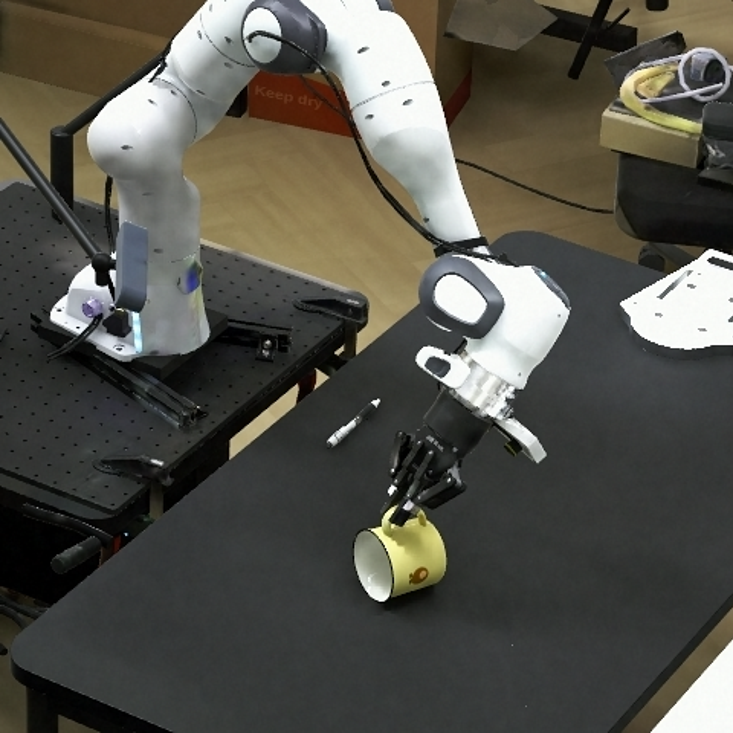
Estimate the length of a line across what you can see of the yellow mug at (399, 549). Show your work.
Actual size ≈ 12.1 cm
Opposite edges: (354, 567), (439, 535)
Size in pixels = √((439 - 354)² + (567 - 535)²) = 91 px
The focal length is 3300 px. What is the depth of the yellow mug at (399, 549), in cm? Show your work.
Distance from the camera = focal length · actual size / size in pixels = 3300 · 12.1 / 91 = 438.8 cm
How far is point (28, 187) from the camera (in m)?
4.98
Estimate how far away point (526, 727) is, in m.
3.95
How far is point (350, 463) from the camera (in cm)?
440.5
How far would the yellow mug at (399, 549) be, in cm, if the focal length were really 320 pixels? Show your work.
Distance from the camera = focal length · actual size / size in pixels = 320 · 12.1 / 91 = 42.5 cm
